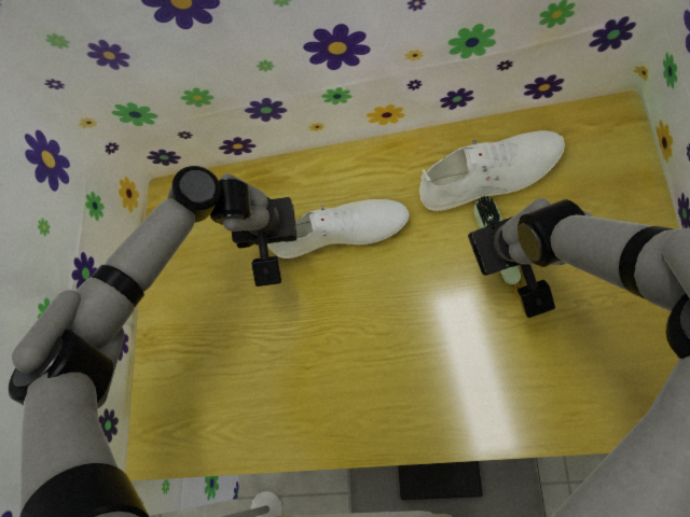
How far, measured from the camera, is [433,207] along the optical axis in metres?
0.985

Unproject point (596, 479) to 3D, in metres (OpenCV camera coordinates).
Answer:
(0.149, 0.131, 0.327)

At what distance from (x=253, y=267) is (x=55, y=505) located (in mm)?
491

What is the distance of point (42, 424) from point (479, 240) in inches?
22.63

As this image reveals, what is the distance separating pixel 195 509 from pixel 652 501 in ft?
5.403

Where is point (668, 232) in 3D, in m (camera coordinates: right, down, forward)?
(0.264, -0.022, 0.448)

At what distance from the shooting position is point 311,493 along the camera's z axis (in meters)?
1.618

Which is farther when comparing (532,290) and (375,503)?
(375,503)

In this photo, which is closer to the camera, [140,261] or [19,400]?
[19,400]

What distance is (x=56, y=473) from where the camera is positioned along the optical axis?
45.3cm

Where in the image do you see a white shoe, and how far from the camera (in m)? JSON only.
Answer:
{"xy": [355, 226], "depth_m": 0.967}

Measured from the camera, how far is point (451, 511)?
1339mm

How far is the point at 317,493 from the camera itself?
1614 millimetres

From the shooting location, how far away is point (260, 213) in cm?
83.3

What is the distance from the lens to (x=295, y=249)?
3.290 ft

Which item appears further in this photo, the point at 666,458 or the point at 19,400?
the point at 19,400

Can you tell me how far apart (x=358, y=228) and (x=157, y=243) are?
37.4cm

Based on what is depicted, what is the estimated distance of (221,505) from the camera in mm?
1673
